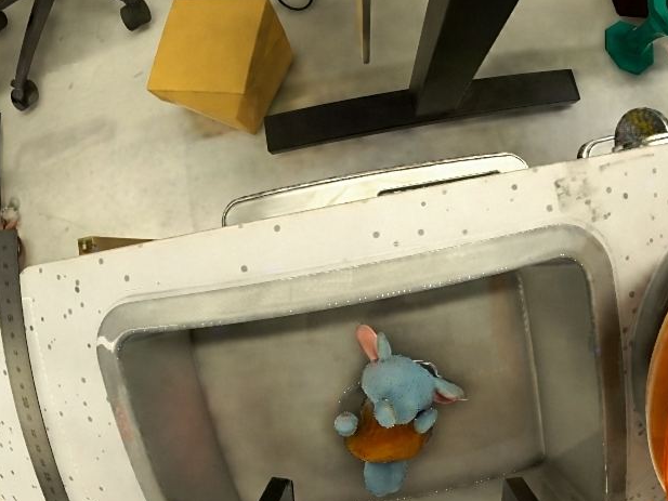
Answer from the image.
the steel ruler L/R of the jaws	left
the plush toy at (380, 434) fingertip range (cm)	7.7
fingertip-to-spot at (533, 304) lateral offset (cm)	right 7.9
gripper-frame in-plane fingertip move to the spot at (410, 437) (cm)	right 0.8 and down 1.3
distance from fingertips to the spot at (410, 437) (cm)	8.2
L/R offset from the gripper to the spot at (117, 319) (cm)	left 13.2
